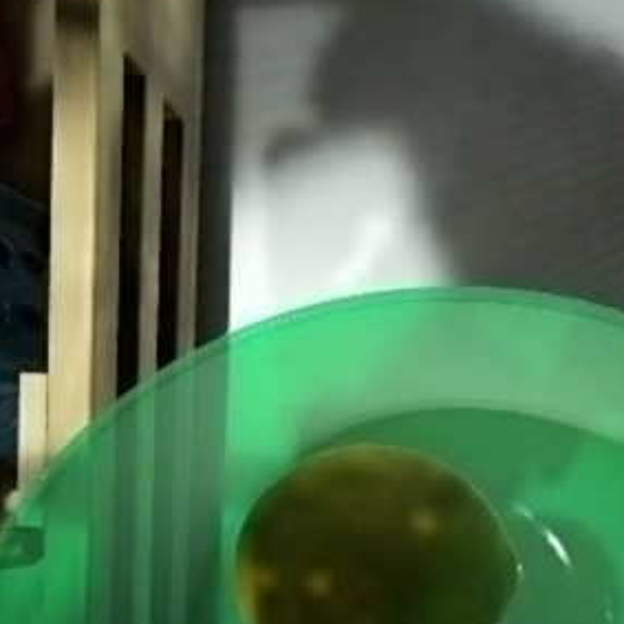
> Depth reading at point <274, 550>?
11.4 centimetres
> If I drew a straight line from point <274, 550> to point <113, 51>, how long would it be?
10.3 centimetres
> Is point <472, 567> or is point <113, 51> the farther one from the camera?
Point <113, 51>
